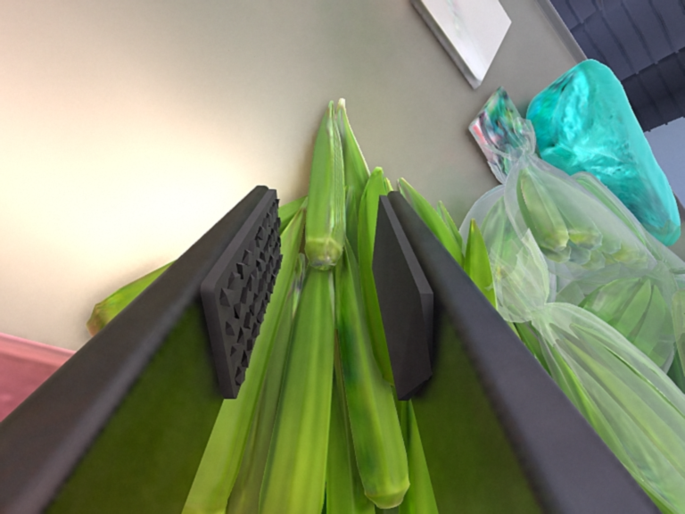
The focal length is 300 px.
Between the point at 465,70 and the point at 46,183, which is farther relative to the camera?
the point at 465,70

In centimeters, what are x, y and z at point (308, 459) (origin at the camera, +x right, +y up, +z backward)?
(-1.3, -7.5, -11.1)

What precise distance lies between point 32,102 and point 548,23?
852 mm

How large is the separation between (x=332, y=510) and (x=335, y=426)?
1.26 inches

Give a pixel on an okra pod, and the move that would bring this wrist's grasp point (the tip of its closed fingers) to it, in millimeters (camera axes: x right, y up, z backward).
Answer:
(328,212), offset (-3, 16, -70)

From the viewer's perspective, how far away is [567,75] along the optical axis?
0.415 metres

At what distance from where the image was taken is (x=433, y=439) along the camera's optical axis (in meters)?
0.043

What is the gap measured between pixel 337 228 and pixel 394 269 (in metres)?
0.103

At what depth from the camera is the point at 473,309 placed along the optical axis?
0.039 meters

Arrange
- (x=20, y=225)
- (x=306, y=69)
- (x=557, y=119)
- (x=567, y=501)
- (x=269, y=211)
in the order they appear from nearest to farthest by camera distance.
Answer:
(x=567, y=501) → (x=269, y=211) → (x=20, y=225) → (x=306, y=69) → (x=557, y=119)

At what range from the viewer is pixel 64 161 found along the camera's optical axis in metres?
0.138

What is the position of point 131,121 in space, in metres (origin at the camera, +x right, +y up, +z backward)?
(-0.111, 0.071, -0.157)

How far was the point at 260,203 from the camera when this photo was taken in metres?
0.074

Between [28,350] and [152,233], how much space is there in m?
0.065

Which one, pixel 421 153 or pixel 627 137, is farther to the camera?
pixel 627 137

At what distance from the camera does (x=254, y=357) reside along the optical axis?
12.6 centimetres

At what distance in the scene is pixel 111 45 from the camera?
0.160m

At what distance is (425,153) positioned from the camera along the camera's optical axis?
29.1cm
